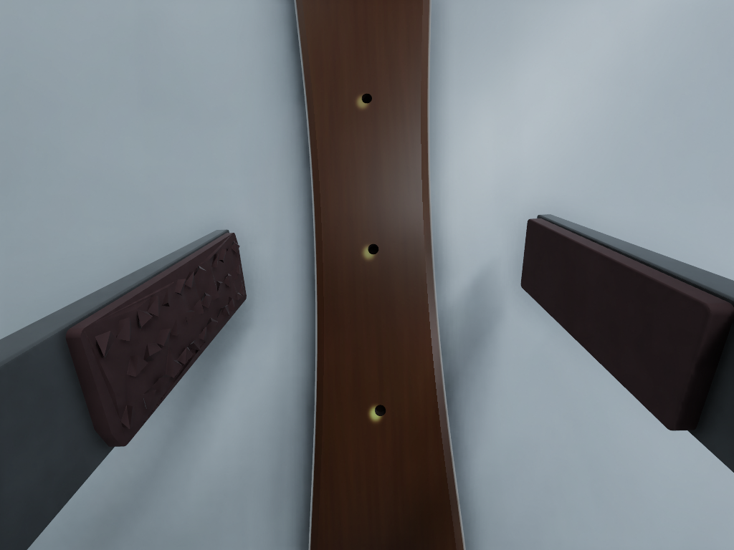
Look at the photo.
the brown wooden board near column 363, row 200 observed depth (cm): 10.7
distance from the brown wooden board near column 363, row 200 to pixel column 187, row 233 (cm): 6.4
pixel column 187, row 233 depth from viewpoint (cm): 12.4
camera depth of pixel column 339, row 103 (cm): 11.0
pixel column 254, row 314 depth from viewpoint (cm): 12.1
pixel column 636, row 187 depth value (cm): 11.9
